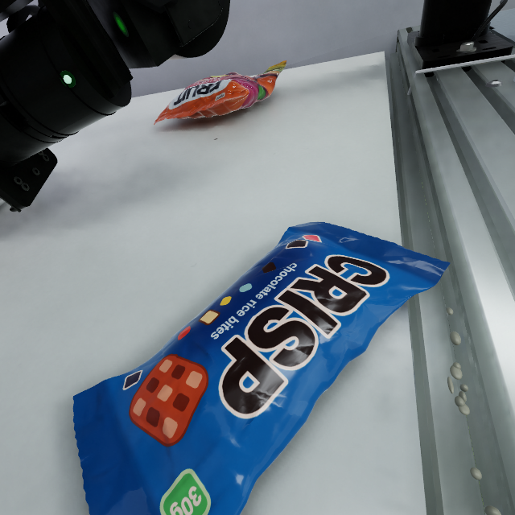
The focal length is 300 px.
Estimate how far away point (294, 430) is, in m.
0.079
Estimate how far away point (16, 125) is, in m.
0.177
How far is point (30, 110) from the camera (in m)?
0.170
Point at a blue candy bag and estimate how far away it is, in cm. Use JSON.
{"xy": [253, 366], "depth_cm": 8.6}
